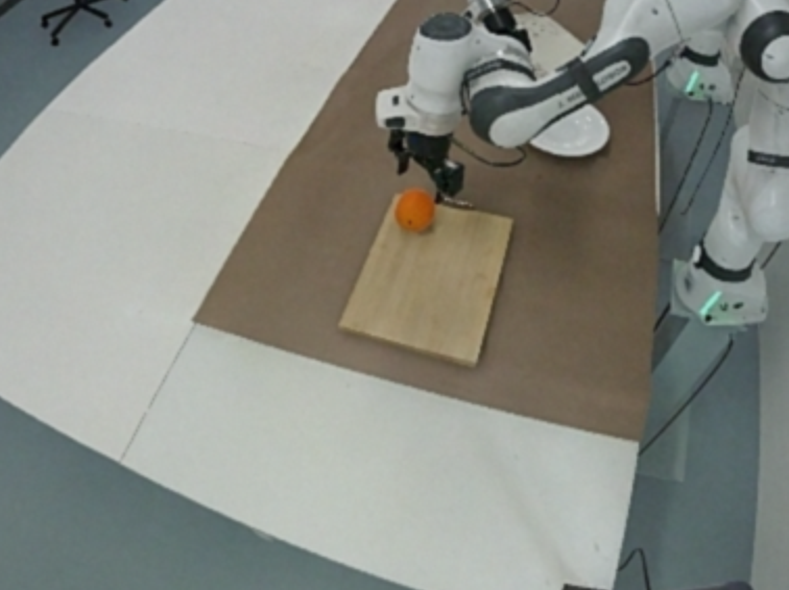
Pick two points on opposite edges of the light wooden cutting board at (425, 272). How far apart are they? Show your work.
Real span ≈ 23.7 cm
Edges: (368, 256), (494, 292)
Apparent span = √((494 - 368)² + (292 - 256)²) = 131 px
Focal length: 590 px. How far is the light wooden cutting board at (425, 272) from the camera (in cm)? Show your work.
Distance from the camera = focal length × real span / apparent span = 590 × 23.7 / 131 = 106.7 cm
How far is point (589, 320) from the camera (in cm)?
100.8
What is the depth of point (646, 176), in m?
1.241
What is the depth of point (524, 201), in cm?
118.8
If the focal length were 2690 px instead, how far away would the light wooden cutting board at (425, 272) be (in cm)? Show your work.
Distance from the camera = focal length × real span / apparent span = 2690 × 23.7 / 131 = 486.7 cm
